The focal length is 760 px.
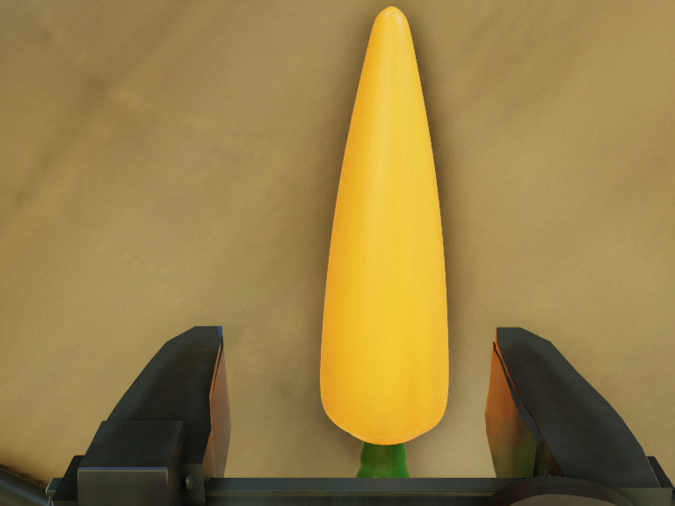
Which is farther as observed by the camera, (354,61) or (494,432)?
(354,61)

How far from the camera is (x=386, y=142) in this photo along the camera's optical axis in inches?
6.18

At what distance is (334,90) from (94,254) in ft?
0.24

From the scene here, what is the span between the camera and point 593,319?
0.626 ft

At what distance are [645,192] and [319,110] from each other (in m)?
0.08

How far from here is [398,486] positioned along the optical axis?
0.12 metres

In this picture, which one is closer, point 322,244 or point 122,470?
point 122,470

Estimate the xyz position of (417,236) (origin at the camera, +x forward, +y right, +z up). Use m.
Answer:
(0.161, 0.017, 0.003)

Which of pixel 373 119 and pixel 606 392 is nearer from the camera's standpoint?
pixel 373 119

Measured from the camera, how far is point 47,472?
0.21m

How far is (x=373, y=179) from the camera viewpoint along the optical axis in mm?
158

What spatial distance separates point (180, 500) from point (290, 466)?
9.5 cm

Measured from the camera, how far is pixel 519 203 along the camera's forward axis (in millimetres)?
180

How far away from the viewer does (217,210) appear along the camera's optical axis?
0.18 m

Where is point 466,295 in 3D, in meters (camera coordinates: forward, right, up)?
(0.189, 0.032, -0.011)

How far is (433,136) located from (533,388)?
0.07 m

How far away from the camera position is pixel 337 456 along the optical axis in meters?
0.21
